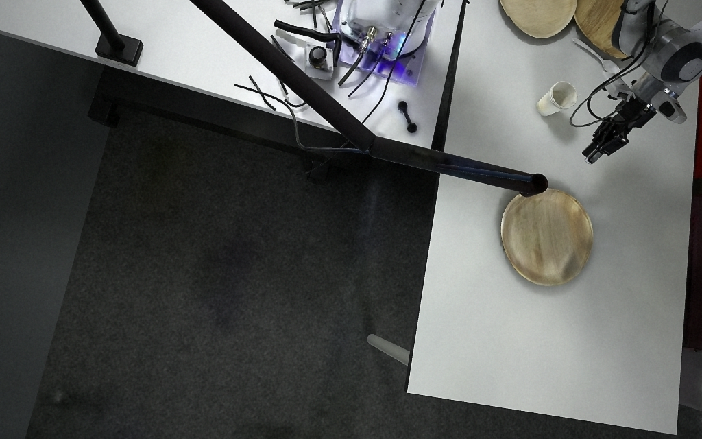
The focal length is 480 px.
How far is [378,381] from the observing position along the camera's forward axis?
189.5cm

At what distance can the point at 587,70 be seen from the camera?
1.382 meters

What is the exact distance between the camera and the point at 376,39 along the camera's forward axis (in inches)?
47.76

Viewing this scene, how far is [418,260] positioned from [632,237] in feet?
2.720

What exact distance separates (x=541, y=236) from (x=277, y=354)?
1.073 meters

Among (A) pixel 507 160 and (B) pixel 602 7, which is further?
(B) pixel 602 7

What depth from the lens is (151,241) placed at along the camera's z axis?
182.6cm

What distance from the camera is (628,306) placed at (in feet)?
4.282

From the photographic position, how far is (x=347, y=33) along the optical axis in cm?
120.8

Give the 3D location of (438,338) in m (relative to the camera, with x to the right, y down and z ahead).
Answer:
(0.218, 0.296, 1.208)

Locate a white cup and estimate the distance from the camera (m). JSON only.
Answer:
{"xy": [565, 96], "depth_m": 1.290}

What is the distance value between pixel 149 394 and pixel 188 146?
0.935m

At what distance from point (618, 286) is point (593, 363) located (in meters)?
0.218

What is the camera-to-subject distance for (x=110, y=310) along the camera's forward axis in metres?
1.771

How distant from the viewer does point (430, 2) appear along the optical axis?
41.02 inches

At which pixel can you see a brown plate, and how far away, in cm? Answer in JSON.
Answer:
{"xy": [528, 236], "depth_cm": 128.1}

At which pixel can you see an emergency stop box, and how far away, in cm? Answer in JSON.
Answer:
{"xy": [321, 56], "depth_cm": 112.8}

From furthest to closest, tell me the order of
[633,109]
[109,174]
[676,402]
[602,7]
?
[109,174], [602,7], [676,402], [633,109]

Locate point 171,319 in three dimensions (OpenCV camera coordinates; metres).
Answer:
(-0.669, 0.373, 1.800)

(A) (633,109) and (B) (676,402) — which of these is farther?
(B) (676,402)
